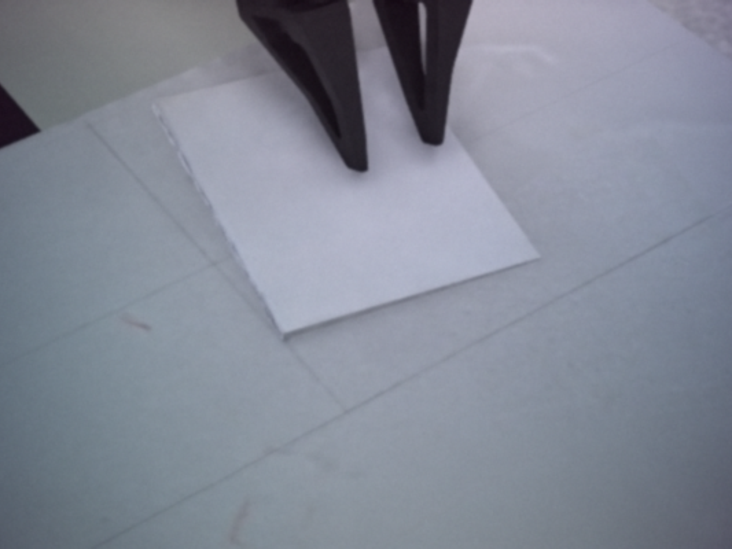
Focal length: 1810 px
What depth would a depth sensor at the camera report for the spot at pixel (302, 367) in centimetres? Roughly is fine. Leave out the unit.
65

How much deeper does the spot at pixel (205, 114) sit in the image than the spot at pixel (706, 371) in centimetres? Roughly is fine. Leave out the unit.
10

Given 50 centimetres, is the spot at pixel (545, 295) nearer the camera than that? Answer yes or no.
no

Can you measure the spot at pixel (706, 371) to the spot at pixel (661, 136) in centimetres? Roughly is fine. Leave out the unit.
13

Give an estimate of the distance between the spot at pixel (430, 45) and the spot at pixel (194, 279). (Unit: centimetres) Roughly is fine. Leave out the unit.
13

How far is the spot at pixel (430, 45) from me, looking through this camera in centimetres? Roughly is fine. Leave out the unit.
71

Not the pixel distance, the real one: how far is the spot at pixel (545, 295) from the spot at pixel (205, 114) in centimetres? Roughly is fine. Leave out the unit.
17

